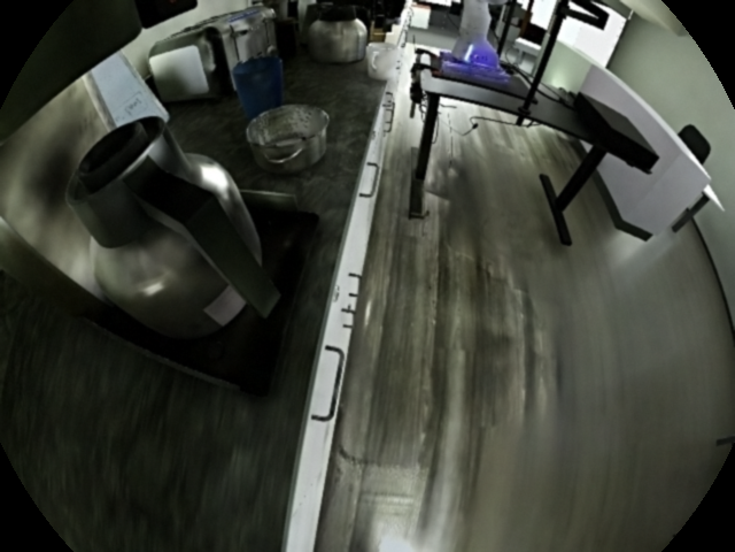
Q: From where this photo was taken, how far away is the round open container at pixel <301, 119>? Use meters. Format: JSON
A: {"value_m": 0.386}
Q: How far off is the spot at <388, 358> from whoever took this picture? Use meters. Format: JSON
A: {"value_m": 1.056}
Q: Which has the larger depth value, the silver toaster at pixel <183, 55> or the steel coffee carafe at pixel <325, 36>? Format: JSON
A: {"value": "steel coffee carafe"}
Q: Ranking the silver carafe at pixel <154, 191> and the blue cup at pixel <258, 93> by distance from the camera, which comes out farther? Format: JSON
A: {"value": "blue cup"}
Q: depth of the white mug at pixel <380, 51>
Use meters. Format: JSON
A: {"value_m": 0.478}
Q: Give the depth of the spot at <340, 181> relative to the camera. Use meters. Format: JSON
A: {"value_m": 0.362}
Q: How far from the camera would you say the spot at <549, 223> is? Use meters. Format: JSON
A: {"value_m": 1.474}
